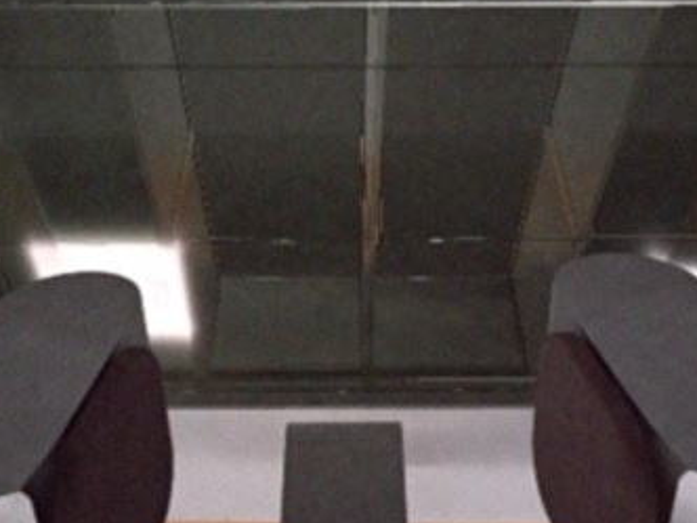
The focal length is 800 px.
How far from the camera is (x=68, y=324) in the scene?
10.6 centimetres

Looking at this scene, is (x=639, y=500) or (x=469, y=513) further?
(x=469, y=513)

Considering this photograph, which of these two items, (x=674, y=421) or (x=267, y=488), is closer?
(x=674, y=421)

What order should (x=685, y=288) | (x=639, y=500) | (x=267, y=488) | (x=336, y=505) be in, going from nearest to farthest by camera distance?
(x=639, y=500) < (x=685, y=288) < (x=336, y=505) < (x=267, y=488)

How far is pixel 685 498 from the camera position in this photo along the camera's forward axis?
8.1 cm

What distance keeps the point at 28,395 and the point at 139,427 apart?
0.054ft

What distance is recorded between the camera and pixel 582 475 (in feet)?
0.327

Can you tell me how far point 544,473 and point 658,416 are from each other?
3.2 cm

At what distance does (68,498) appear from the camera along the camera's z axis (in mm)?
85

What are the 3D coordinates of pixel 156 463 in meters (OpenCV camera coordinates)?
(-0.027, 0.028, 0.111)

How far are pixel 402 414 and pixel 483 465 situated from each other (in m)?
0.061

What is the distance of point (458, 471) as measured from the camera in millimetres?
370

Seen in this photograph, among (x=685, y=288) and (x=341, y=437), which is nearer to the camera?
(x=685, y=288)

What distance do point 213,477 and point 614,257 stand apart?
0.293 metres

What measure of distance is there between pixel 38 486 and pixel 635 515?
0.062 m

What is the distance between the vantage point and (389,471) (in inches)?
8.51

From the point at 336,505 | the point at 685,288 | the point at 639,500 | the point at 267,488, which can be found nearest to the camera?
the point at 639,500

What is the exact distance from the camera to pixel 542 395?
112mm

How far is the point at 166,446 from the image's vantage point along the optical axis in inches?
4.55

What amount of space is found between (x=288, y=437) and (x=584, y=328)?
13.7 centimetres

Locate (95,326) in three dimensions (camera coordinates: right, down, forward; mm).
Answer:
(-34, 9, 105)

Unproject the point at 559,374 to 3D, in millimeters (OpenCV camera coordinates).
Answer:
(28, 15, 105)

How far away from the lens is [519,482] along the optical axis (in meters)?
0.379
